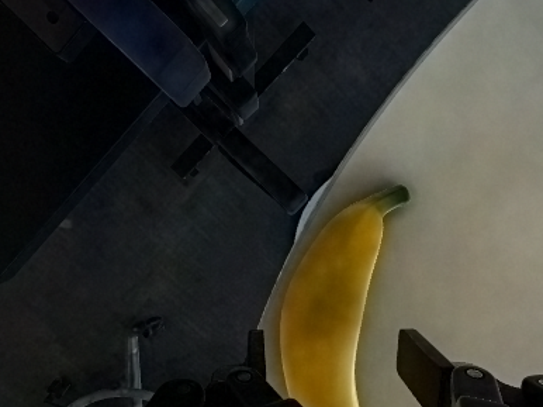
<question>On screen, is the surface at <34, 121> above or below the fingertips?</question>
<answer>Above</answer>
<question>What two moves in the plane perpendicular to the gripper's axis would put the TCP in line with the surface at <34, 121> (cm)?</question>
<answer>Left by 15.4 centimetres; up by 10.5 centimetres</answer>
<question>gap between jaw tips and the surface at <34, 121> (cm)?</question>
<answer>About 19.5 centimetres</answer>
